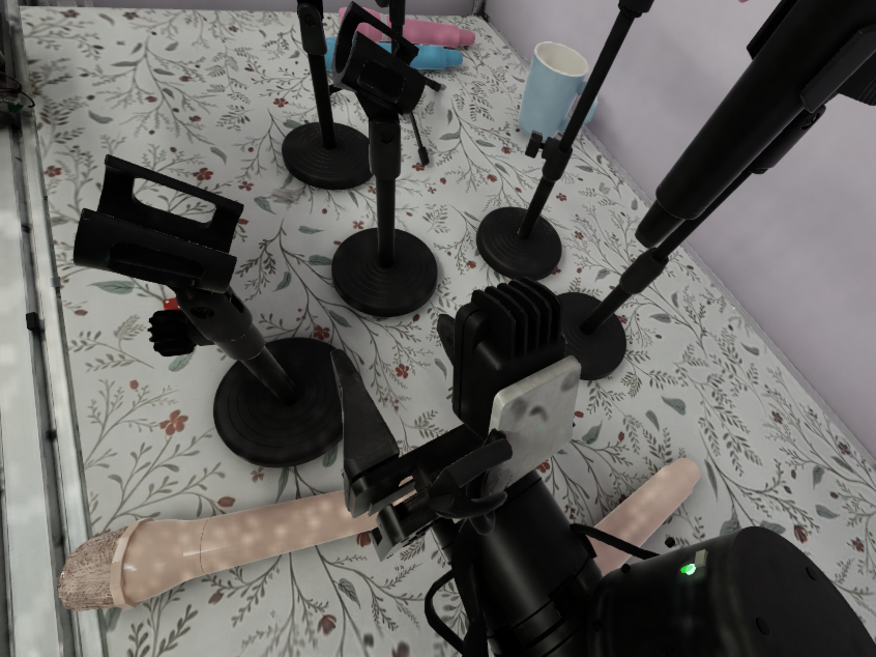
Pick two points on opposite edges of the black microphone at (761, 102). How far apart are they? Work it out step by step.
Actual size: about 3.3 cm
Opposite edges: (737, 79), (785, 126)
Size in the image = sqrt((785 - 737)^2 + (126 - 79)^2) = 67 px
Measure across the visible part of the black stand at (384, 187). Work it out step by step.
Actual size: about 23.6 cm
Opposite edges: (384, 24), (384, 316)
Size in the image = 316 - 24 = 292 px
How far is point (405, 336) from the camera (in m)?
0.383
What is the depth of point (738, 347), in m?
0.491
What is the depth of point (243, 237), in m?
0.391
